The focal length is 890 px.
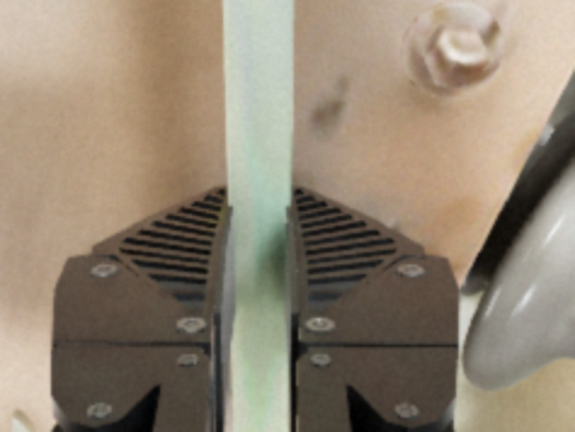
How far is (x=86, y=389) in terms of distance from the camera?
12.2 centimetres

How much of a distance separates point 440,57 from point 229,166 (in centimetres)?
6.1

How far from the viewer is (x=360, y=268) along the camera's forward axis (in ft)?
0.538

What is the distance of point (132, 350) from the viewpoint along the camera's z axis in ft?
0.433

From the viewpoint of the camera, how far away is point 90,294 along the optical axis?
0.150 meters

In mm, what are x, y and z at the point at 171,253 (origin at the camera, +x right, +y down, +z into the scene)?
(-22, 7, 167)

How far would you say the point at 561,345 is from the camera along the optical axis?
298 millimetres

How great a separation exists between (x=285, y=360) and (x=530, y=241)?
0.091 meters

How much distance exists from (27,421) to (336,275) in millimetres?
156

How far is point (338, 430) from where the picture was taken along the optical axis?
0.365ft

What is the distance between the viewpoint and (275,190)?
7.46 inches

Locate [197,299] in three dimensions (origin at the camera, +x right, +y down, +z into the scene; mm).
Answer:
(-15, 14, 151)

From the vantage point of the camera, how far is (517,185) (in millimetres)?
297

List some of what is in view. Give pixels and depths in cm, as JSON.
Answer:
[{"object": "flange bolt", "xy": [459, 49], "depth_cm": 21.1}]
